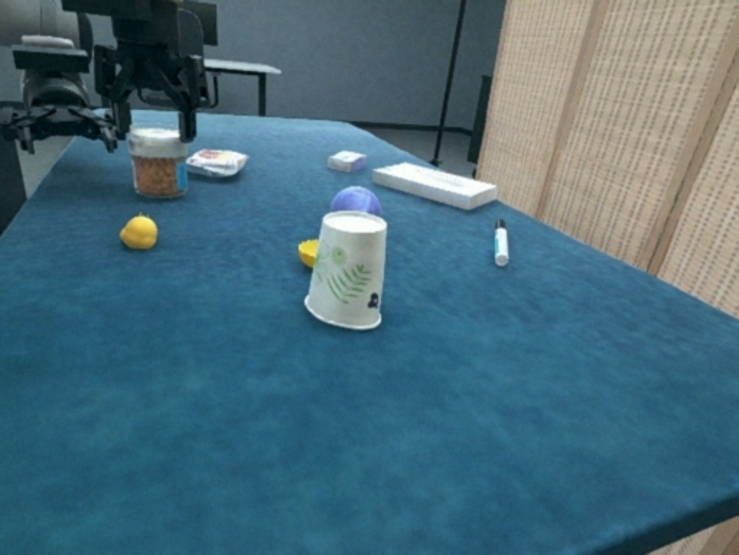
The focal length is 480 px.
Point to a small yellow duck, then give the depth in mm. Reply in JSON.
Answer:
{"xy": [136, 239], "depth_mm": 485}

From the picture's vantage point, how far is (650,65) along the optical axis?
3.677ft

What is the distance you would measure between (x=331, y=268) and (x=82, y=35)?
0.667m

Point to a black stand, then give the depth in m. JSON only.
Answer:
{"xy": [461, 20], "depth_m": 1.513}

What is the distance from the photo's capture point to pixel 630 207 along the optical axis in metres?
1.164

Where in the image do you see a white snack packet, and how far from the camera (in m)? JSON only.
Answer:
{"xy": [211, 168], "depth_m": 0.746}

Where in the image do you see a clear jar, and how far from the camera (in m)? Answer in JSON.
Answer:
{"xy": [160, 172], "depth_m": 0.627}

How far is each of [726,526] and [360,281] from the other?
32.30 inches

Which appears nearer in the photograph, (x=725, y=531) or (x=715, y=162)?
(x=725, y=531)

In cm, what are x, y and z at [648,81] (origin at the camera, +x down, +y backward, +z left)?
(-45.9, -112.3, -65.6)

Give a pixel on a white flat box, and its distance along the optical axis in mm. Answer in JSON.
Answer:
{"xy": [464, 198], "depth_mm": 749}

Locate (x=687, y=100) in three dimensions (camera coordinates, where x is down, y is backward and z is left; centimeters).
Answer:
(-37.7, -102.0, -67.9)

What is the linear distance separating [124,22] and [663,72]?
1102mm

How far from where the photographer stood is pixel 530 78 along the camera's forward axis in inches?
62.91

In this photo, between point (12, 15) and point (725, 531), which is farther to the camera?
point (725, 531)

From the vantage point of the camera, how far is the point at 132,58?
0.582 metres

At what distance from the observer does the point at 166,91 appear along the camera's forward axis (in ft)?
1.933

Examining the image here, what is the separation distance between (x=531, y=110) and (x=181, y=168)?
1.297 meters

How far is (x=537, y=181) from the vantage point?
154.8 cm

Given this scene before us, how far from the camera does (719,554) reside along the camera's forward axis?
78.9 cm

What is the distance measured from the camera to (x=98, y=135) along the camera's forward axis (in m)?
0.695

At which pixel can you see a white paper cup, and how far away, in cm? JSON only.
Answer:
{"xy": [347, 288], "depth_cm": 38.6}

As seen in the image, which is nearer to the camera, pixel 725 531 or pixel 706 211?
pixel 725 531
